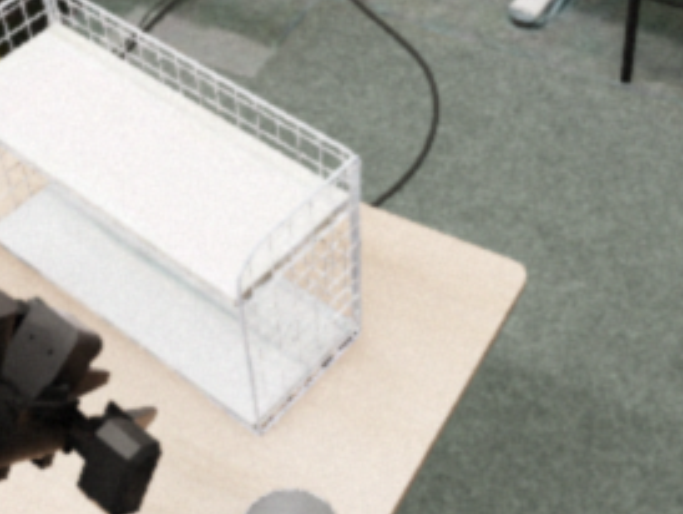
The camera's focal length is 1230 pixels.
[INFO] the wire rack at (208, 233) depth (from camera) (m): 1.06
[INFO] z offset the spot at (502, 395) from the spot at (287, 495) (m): 0.97
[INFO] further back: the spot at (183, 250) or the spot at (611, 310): spot at (611, 310)
